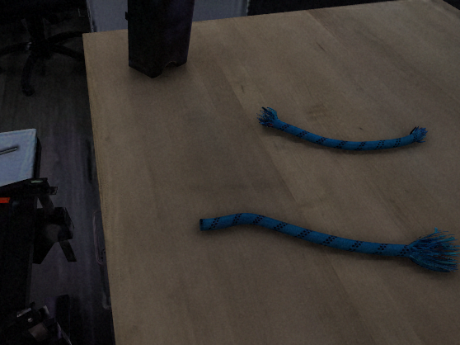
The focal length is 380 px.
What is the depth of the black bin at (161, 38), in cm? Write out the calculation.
True size ≈ 10.4 cm
Edge pixels: (127, 39), (189, 39)
Size in pixels = 189 − 127 = 62 px
Distance = focal length × true size ÷ size in pixels = 380 × 10.4 ÷ 62 = 63.7 cm
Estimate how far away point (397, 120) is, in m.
0.582
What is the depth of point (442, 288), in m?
0.394
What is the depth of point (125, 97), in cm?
62.5
